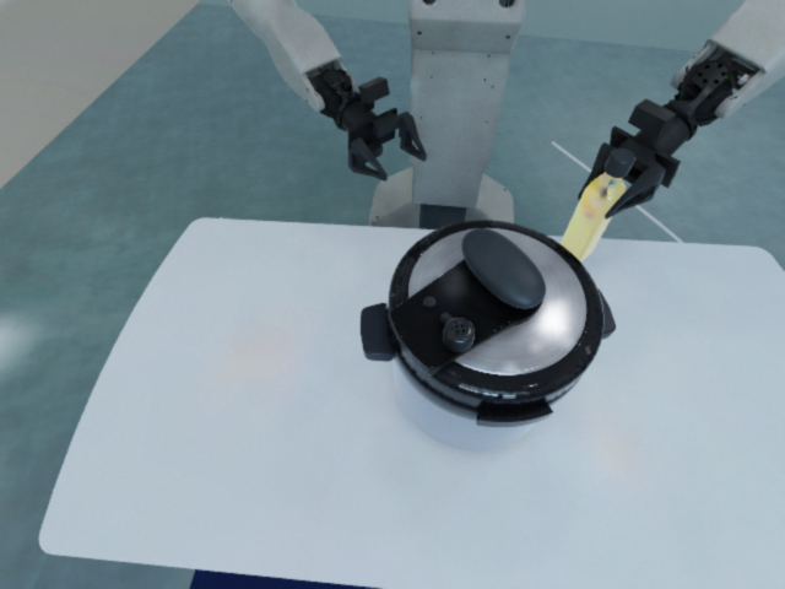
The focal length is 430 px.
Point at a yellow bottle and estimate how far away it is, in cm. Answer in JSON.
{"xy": [606, 188], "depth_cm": 59.7}
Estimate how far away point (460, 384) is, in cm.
44.6
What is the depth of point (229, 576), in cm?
81.1
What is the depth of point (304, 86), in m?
0.792
